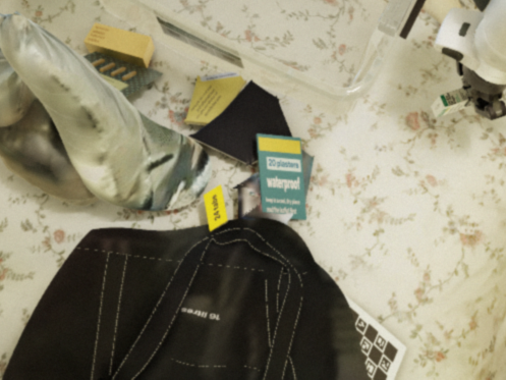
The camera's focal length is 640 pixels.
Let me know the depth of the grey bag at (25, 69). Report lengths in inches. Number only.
32.9
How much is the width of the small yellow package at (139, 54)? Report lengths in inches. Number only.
2.1
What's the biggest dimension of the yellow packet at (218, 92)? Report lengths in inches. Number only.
4.8
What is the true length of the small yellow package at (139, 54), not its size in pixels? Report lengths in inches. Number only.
4.7
